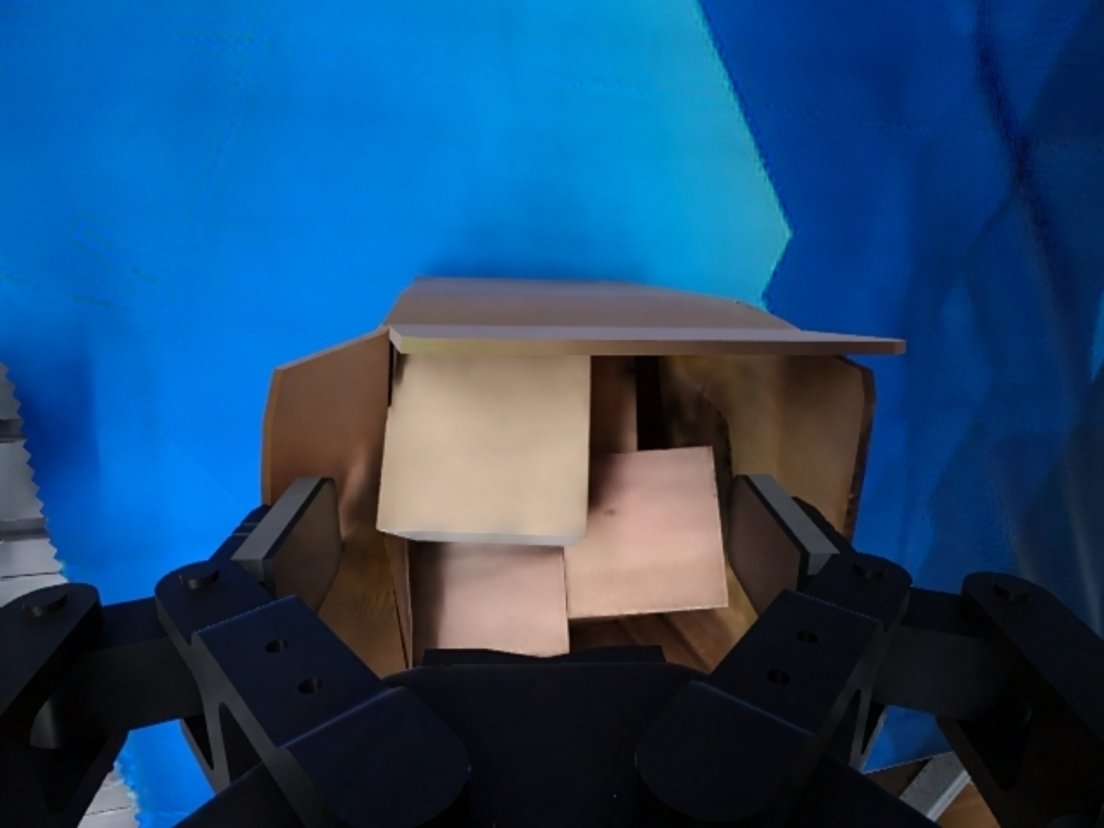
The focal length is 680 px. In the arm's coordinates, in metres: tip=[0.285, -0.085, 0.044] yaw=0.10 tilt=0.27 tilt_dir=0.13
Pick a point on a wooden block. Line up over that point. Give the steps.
Wooden block: pixel (664, 547)
Where the gripper would land: (530, 495)
Offset right in the image ≈ 0.050 m
Offset up in the image ≈ -0.034 m
Image right, in the arm's axes = (cos(yaw), sin(yaw)) = (cos(0.10), sin(0.10)) = (0.995, 0.100)
Image up, in the arm's axes = (-sin(yaw), cos(yaw)) = (-0.100, 0.995)
Move = offset right × image right + offset up × image up = 0.050 × (0.995, 0.100) + (-0.034) × (-0.100, 0.995) = (0.053, -0.029) m
Target = tip + move = (0.285, -0.085) + (0.053, -0.029) = (0.338, -0.114) m
Distance to move = √(0.053² + (-0.029)²) = 0.060 m
Lined up before moving (within 0.02 m)? 0.060 ≥ 0.02, so no
